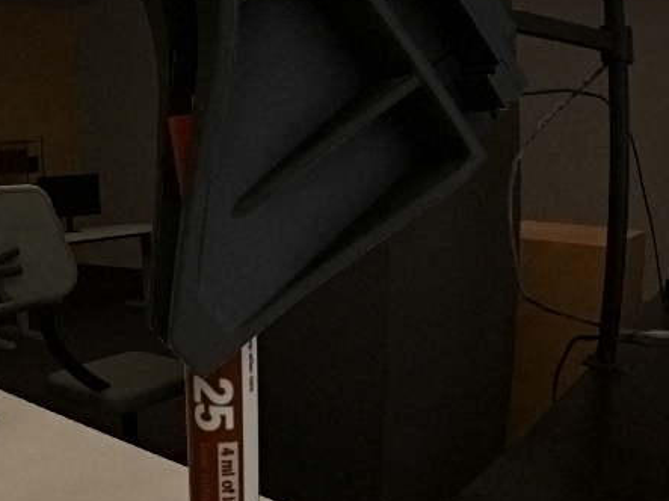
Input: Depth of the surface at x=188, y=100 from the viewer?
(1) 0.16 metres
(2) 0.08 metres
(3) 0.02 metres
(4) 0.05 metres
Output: 1
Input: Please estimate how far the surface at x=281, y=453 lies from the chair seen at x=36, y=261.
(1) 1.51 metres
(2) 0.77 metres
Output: 2
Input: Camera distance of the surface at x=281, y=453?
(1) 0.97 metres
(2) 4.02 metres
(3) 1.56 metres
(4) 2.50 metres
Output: 3
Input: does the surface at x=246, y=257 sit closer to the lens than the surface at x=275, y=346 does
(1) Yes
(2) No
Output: 1
